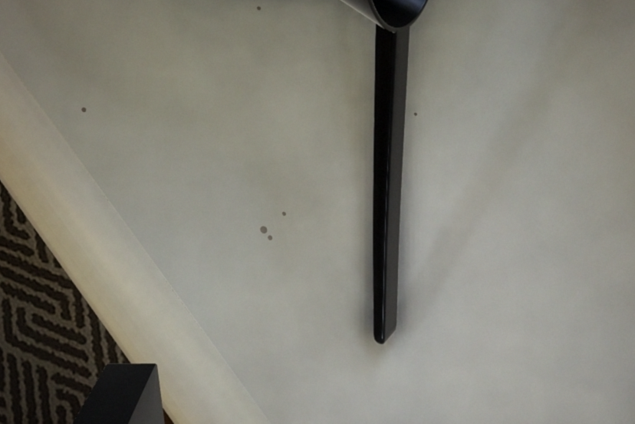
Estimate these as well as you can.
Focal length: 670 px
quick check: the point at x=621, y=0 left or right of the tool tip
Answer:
Confirmed: right.
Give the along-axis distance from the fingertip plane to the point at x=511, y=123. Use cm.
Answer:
9.0 cm ahead.
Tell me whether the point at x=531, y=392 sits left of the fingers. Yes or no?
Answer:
No
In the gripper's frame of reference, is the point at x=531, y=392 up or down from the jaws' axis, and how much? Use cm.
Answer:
The gripper should go 4.2 cm down.
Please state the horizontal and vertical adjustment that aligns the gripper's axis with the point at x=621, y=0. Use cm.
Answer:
Move 6.6 cm right and 5.2 cm up.
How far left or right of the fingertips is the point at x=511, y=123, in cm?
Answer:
Close to 3.5 cm right.
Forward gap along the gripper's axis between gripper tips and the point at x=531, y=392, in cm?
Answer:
Roughly 6.2 cm ahead of the tips.
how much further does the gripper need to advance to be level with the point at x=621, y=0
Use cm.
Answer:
10.4 cm forward.
